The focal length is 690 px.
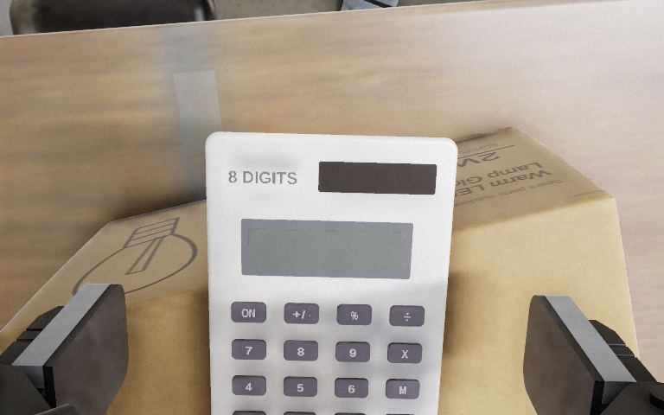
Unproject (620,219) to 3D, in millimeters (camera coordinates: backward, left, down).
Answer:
(-253, -105, 4)

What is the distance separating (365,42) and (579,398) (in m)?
0.152

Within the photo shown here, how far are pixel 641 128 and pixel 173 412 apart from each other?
0.596 ft

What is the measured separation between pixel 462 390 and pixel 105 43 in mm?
162

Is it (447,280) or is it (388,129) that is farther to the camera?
(388,129)

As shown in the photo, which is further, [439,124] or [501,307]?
[439,124]

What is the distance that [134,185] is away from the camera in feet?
0.821

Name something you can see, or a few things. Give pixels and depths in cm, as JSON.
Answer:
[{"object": "calculator", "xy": [362, 284], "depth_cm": 15.7}]

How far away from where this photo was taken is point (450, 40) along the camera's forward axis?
0.772 ft

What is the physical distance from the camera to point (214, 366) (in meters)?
0.163

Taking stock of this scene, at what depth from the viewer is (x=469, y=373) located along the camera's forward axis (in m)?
0.171

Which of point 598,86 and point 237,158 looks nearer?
point 237,158

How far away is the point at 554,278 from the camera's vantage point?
16.4 cm

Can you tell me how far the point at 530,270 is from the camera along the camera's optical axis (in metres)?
0.164

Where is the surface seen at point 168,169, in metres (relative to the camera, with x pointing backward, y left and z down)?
(-0.249, 0.059, -0.014)

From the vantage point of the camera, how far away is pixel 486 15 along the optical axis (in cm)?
23.3

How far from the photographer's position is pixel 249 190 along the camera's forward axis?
151 millimetres
